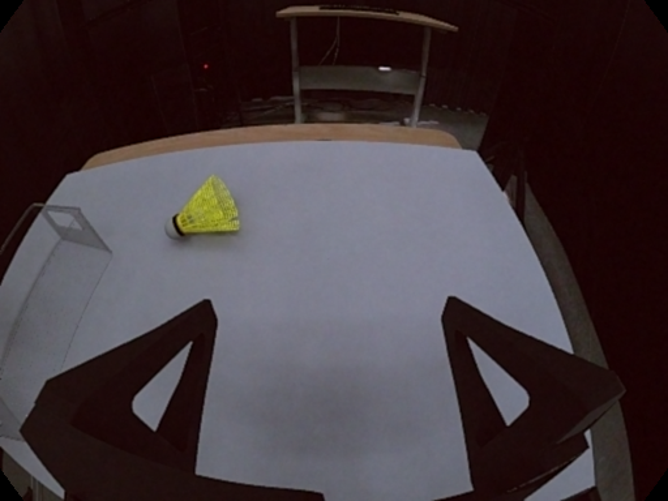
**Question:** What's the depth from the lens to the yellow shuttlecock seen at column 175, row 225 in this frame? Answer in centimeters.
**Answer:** Approximately 24.9 cm

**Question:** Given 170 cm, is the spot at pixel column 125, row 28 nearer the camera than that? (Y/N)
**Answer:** Y

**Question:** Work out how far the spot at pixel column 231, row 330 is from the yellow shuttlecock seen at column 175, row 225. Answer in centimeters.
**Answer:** Approximately 12.6 cm

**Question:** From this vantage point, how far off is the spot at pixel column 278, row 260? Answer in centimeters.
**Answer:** Approximately 25.6 cm

